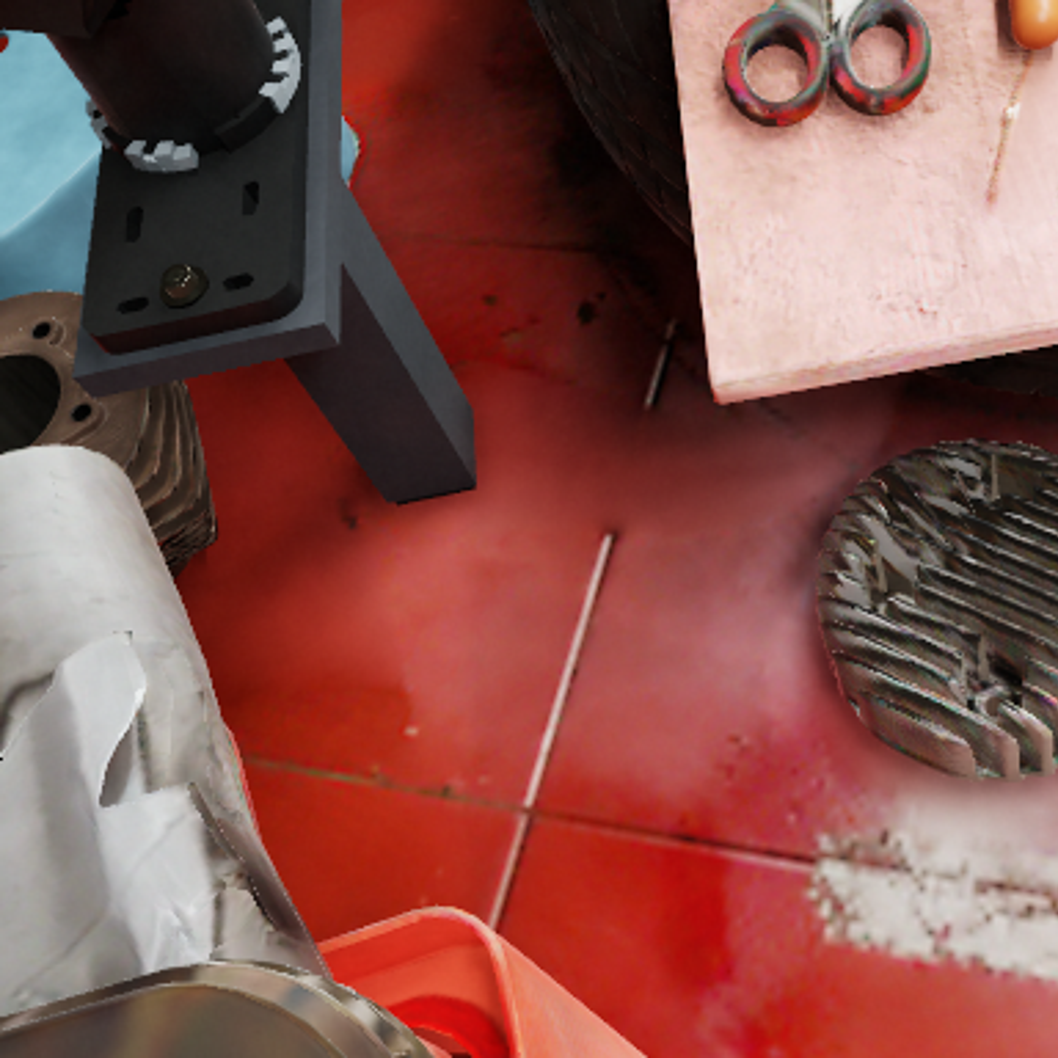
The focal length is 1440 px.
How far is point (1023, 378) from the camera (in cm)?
61.6
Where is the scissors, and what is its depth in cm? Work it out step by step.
Pixel: (844, 23)
Endpoints: (721, 63), (930, 63)
Size in the image = 930 - 721 = 209 px
Real size ≈ 6.7 cm
Distance = focal length · real size / size in the image = 1440 · 6.7 / 209 = 46.2 cm
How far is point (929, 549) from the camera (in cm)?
55.9
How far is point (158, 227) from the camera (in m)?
0.47
